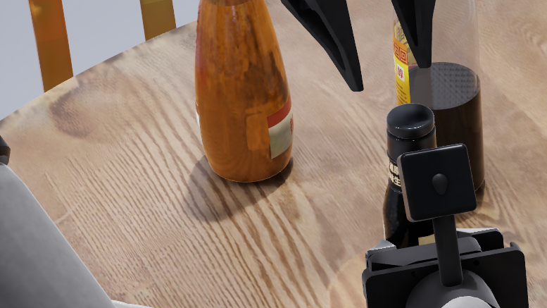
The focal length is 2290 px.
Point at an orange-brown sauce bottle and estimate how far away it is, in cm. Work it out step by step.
Position in the image: (227, 34)
Edge pixels: (195, 85), (286, 76)
Size in the image = sqrt((286 - 195)^2 + (85 - 76)^2) = 91 px
True size ≈ 7.1 cm
Depth = focal length * true size / size in the image = 2290 * 7.1 / 91 = 178.7 cm
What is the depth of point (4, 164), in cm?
101.6
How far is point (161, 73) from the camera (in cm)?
193.6
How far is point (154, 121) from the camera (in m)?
1.88
